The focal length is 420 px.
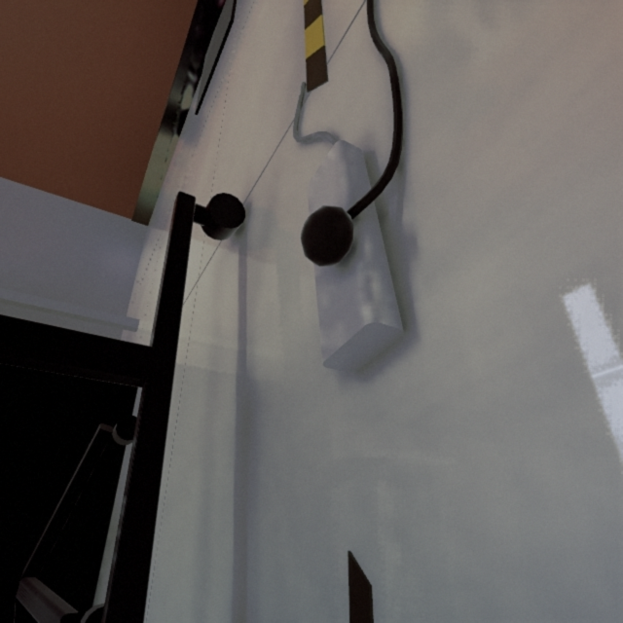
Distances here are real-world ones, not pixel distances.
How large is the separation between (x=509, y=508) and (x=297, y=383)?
204mm

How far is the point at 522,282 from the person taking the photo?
18.2 centimetres

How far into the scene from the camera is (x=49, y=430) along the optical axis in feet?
3.529

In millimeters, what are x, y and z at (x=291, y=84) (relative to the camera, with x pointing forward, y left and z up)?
(590, 28, 316)

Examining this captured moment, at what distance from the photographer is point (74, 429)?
3.623 ft

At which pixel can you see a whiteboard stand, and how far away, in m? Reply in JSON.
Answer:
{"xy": [148, 462], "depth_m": 0.376}

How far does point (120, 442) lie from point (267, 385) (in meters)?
0.736

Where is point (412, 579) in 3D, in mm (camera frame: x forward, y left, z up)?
(194, -46, -123)

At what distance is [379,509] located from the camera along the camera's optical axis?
225 mm

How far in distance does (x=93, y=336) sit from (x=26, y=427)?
84.3 cm

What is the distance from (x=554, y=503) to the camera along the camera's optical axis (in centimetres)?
14.8

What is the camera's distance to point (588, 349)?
151mm

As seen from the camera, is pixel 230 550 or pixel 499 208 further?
pixel 230 550

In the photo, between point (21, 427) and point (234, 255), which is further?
point (21, 427)

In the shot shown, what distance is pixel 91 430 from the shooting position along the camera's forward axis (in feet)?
3.686

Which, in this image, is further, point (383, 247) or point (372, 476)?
point (383, 247)

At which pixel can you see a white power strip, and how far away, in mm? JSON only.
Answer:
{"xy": [348, 318], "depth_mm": 250}

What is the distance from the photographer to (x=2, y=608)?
0.893 meters

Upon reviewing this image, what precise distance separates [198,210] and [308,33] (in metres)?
0.283
